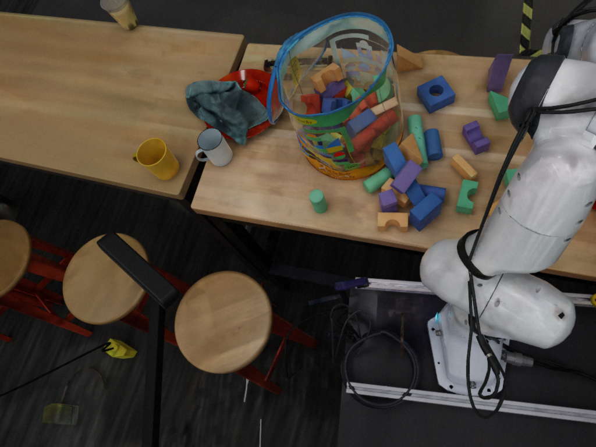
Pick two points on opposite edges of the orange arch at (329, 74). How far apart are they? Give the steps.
True size: about 8.4 cm
Opposite edges: (313, 86), (340, 68)
Size in pixels = sqrt((340 - 313)^2 + (86 - 68)^2) = 32 px
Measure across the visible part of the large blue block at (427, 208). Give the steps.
True size: about 10.0 cm
Opposite edges: (411, 224), (440, 198)
Size in pixels = sqrt((440 - 411)^2 + (224 - 198)^2) = 39 px
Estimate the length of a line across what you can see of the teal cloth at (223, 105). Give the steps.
True size: about 14.4 cm
Opposite edges: (209, 124), (239, 87)
Size in pixels = sqrt((239 - 209)^2 + (124 - 87)^2) = 48 px
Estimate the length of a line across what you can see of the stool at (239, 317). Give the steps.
True size: about 31.5 cm
Opposite edges: (221, 373), (252, 278)
Size in pixels = sqrt((252 - 221)^2 + (373 - 278)^2) = 100 px
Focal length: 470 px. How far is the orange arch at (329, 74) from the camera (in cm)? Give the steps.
Distance from the camera = focal length * true size / size in pixels = 470 * 8.4 / 32 = 123.4 cm
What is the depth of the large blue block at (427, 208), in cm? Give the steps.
Distance from the camera = focal length * true size / size in pixels = 470 * 10.0 / 39 = 120.5 cm
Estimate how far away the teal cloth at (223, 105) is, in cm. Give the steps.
Distance from the camera = focal length * true size / size in pixels = 470 * 14.4 / 48 = 141.0 cm
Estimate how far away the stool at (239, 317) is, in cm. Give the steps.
Distance from the camera = focal length * true size / size in pixels = 470 * 31.5 / 100 = 148.1 cm
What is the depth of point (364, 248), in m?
2.278
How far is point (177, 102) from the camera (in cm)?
151.0
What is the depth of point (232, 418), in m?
2.108
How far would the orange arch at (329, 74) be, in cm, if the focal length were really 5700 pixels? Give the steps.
Distance from the camera = focal length * true size / size in pixels = 5700 * 8.4 / 32 = 1496.2 cm
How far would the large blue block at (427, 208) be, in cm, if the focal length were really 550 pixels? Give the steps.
Distance from the camera = focal length * true size / size in pixels = 550 * 10.0 / 39 = 141.0 cm
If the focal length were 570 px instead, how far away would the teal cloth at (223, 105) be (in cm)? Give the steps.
Distance from the camera = focal length * true size / size in pixels = 570 * 14.4 / 48 = 171.0 cm
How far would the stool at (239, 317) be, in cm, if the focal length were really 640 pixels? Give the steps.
Distance from the camera = focal length * true size / size in pixels = 640 * 31.5 / 100 = 201.6 cm
